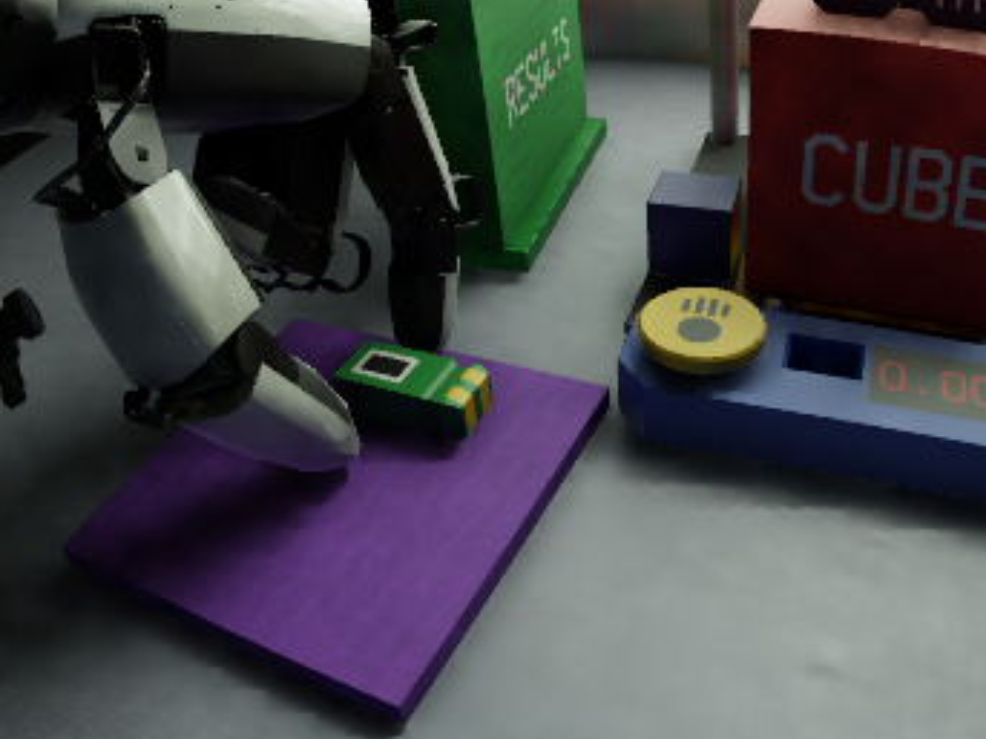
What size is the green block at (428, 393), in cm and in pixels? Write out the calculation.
Physical span ~ 4.7 cm
Opposite edges: (336, 373), (488, 407)
Apparent span = sqrt((488 - 336)**2 + (407 - 373)**2) = 156 px
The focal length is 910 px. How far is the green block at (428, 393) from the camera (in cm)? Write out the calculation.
Distance from the camera = focal length * physical span / apparent span = 910 * 4.7 / 156 = 27.4 cm
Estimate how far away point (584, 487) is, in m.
0.254
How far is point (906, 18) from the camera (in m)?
0.240
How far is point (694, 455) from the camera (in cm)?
25.6
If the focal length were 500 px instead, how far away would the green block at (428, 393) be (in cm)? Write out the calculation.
Distance from the camera = focal length * physical span / apparent span = 500 * 4.7 / 156 = 15.1 cm
